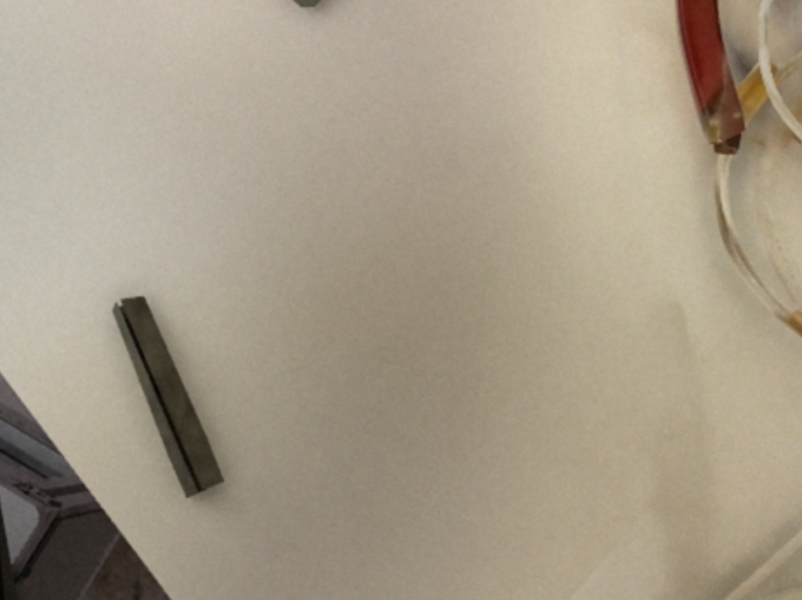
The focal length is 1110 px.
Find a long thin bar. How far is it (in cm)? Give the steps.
Location: (153, 380)
Opposite edges: (128, 298), (204, 489)
Apparent size = √((204 − 128)² + (489 − 298)²) = 206 px
Physical size ≈ 6.4 cm
Distance from the camera = focal length × physical size / apparent size = 1110 × 6.4 / 206 = 34.5 cm
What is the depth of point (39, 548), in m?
0.621
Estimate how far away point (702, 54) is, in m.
0.336
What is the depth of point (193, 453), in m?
0.340
